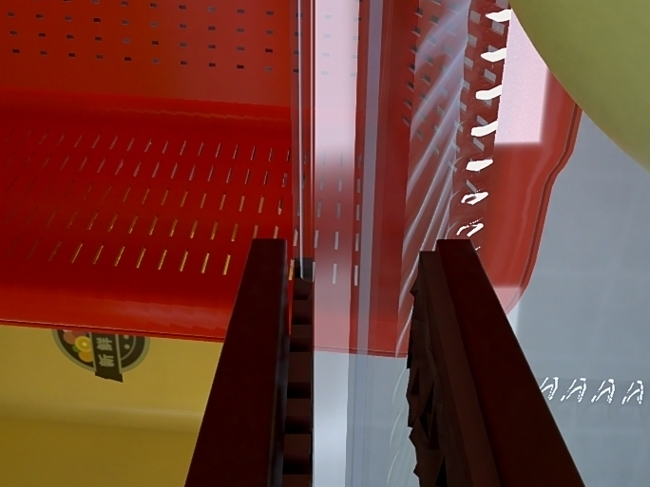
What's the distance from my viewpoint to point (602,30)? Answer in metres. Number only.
0.061
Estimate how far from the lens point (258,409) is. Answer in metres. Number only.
0.057
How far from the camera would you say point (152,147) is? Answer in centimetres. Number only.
29.7
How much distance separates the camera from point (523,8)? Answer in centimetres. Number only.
7.0
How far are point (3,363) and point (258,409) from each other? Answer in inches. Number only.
14.3
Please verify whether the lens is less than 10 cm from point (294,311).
Yes.
